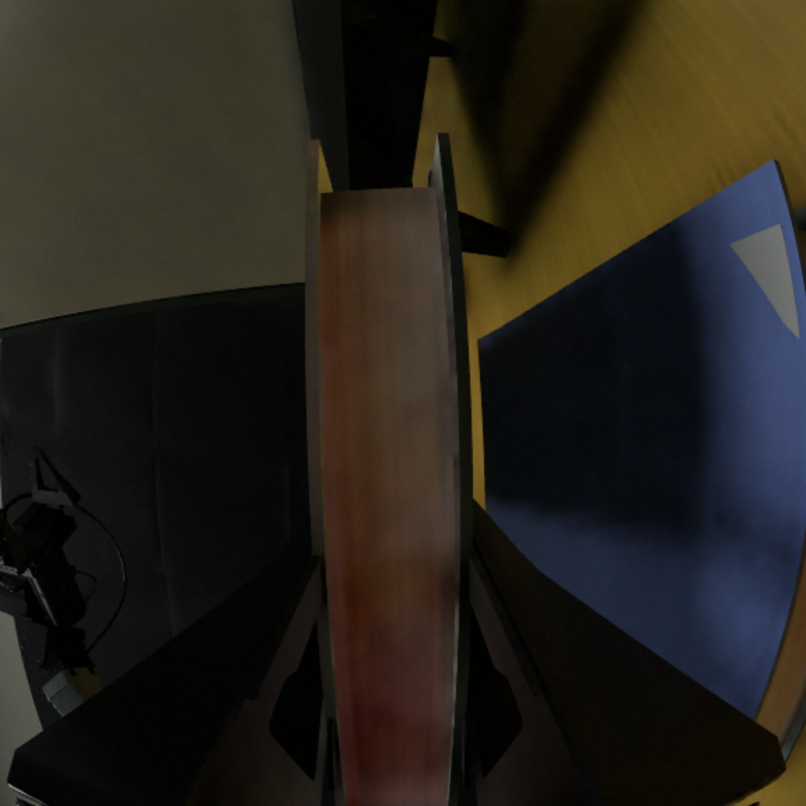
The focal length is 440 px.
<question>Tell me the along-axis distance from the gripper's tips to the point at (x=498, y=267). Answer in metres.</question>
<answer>0.279 m.</answer>
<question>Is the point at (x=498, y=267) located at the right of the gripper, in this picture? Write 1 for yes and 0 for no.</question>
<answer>1</answer>
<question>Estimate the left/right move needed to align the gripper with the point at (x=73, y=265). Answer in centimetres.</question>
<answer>Left 20.7 cm.</answer>
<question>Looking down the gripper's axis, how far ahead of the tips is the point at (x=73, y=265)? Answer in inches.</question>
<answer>6.9 in.</answer>
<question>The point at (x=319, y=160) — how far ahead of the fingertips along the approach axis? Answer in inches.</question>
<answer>0.6 in.</answer>
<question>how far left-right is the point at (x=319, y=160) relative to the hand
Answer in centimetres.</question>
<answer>Left 1.5 cm.</answer>
